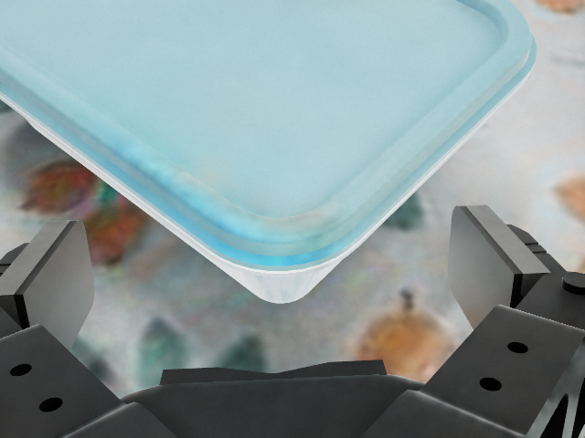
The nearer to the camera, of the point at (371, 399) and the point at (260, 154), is the point at (371, 399).
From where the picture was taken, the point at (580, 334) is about 0.079 meters away.
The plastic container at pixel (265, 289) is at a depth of 0.153 meters.
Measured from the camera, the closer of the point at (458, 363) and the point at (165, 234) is the point at (458, 363).
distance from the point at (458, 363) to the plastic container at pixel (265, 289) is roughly 0.084 meters
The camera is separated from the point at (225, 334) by 0.162 meters.
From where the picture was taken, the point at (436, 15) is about 0.170 meters away.
